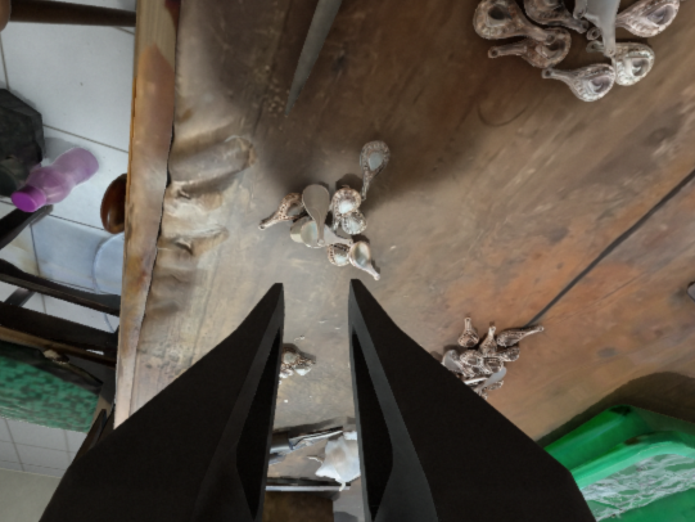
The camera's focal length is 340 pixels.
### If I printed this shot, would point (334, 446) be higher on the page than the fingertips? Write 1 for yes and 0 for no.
0

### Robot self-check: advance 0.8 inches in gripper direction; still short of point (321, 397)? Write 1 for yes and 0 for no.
1

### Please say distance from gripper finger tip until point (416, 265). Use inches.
2.2 inches

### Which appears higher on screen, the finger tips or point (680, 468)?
The finger tips

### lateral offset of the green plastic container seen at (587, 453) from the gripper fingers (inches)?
Right by 6.8 inches

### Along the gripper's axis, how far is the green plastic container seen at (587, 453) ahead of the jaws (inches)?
0.5 inches

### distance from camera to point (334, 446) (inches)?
9.4 inches

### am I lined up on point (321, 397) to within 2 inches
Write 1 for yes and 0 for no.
0

